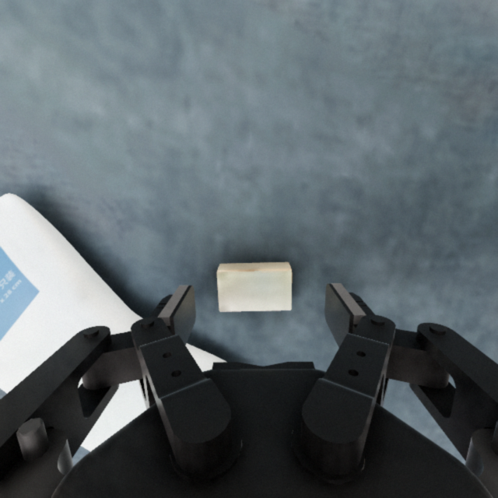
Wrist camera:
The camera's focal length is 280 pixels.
need to line the fingers up with the spot at 12,56, which way, left or right? -> left
how much left or right till im lined up with the spot at 184,159
Report lengths in centimeters. -> left 4.1
teleop check: sideways distance from claw to the spot at 191,109, in centimeters? -> left 3.6
